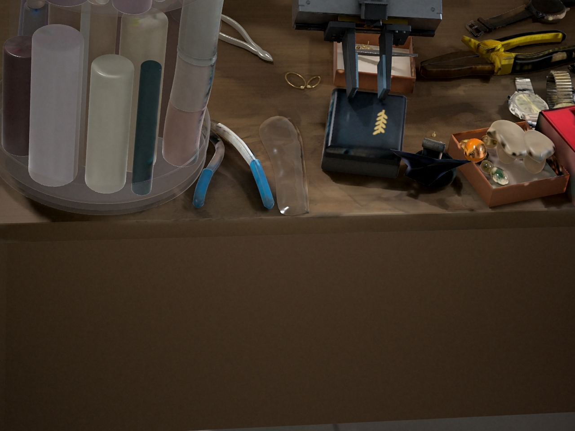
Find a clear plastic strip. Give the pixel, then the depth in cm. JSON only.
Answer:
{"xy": [290, 199], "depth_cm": 169.2}

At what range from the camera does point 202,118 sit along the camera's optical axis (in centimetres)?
166.6

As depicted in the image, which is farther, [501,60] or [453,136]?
[501,60]

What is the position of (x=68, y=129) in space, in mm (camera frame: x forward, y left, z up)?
(1604, 209, 82)

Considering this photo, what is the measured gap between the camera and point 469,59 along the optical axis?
6.232 ft

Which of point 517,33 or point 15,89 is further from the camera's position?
point 517,33

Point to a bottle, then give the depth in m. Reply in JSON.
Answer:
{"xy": [201, 22], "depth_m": 1.582}

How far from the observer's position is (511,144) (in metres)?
1.74

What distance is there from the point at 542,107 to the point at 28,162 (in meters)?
0.57

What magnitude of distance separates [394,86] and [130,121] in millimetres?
369

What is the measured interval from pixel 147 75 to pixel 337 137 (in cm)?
25.1

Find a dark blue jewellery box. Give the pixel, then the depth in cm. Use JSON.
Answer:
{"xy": [367, 134], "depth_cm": 173.0}

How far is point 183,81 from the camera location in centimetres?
163.1

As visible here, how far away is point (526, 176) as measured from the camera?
175.9cm

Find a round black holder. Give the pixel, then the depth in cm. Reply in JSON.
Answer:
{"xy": [434, 167], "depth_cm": 171.4}

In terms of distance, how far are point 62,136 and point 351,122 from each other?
1.017 ft

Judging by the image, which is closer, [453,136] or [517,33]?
[453,136]

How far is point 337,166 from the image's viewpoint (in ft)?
5.69

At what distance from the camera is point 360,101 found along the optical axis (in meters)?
1.75

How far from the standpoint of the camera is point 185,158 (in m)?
1.68

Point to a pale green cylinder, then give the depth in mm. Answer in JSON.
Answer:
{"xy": [112, 120], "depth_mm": 1588}

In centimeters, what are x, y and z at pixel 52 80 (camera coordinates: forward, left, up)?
(156.2, 21.8, 12.5)
